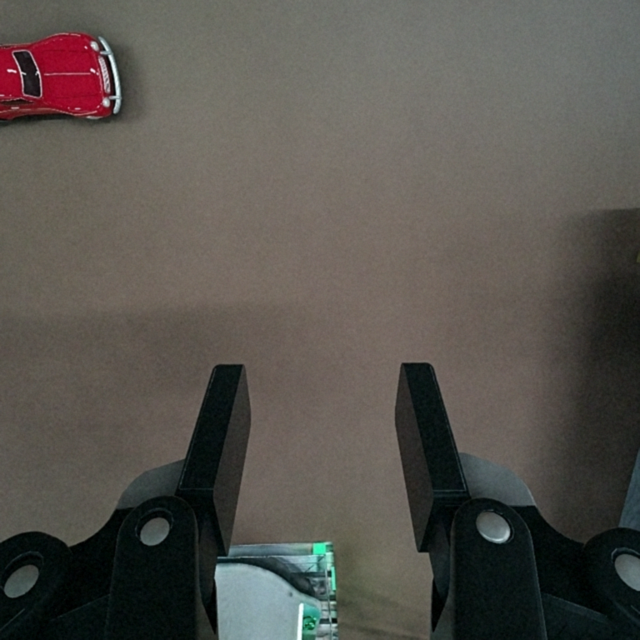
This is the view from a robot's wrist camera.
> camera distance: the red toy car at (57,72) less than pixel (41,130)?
Yes
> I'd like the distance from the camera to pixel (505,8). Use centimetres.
The depth is 27.0 cm.
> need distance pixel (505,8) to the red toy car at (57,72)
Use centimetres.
About 28.3 cm.
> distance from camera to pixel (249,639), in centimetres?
Its depth is about 39.0 cm.
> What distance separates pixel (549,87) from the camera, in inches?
It's about 11.3 in away.
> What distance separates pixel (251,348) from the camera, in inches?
Somewhere near 14.4 in.
